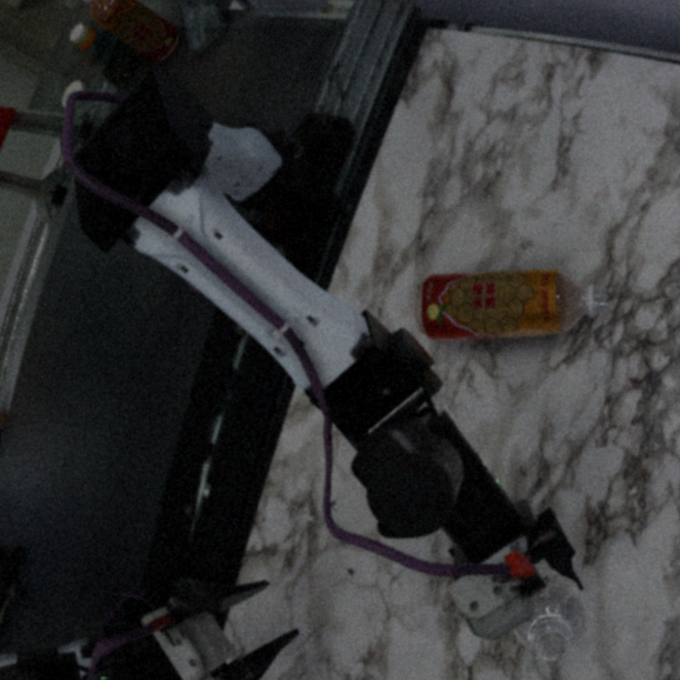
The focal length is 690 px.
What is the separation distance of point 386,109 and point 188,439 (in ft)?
1.598

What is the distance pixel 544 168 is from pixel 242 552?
0.580 metres

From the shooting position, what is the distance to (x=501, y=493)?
50.9 centimetres

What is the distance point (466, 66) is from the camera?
777mm

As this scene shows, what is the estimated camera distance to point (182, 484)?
2.859 feet

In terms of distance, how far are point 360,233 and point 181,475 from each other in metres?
0.383

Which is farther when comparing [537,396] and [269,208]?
[269,208]

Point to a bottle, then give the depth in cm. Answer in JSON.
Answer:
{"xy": [144, 35], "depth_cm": 97.1}

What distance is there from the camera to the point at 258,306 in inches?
17.92

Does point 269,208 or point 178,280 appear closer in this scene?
point 269,208

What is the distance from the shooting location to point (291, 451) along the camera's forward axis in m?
0.804

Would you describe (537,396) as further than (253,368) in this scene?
No

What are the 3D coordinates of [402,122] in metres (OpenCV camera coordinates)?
(0.070, -0.263, 0.806)

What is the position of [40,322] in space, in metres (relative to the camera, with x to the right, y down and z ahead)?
(-0.492, -0.024, 1.067)

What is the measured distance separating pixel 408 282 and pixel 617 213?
0.241 m

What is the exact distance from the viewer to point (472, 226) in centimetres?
74.0

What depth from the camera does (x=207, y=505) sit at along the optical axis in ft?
2.782

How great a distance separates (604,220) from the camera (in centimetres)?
67.0
